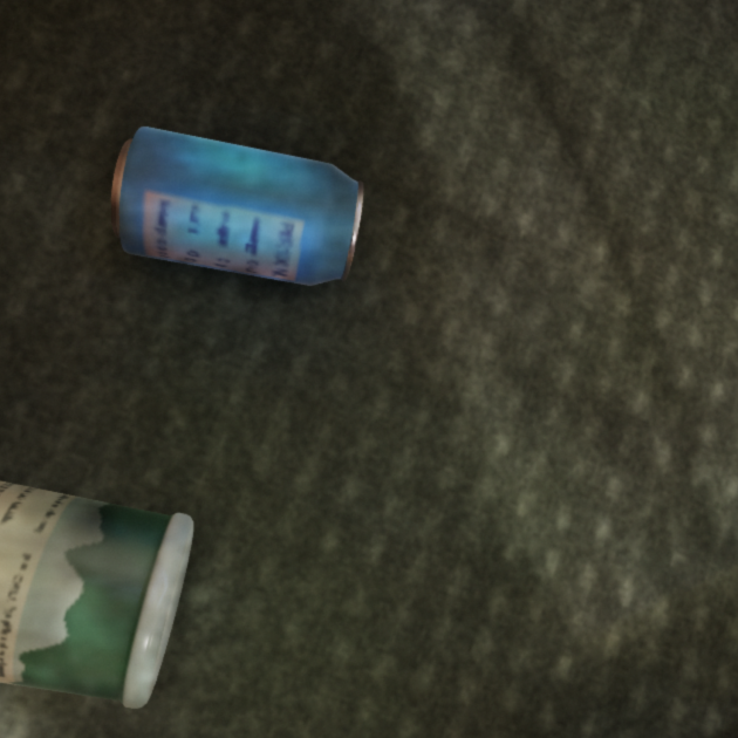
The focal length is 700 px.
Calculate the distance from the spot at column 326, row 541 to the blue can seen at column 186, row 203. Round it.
8 inches
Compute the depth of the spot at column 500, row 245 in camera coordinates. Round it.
17 inches
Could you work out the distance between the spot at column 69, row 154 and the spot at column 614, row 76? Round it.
13 inches
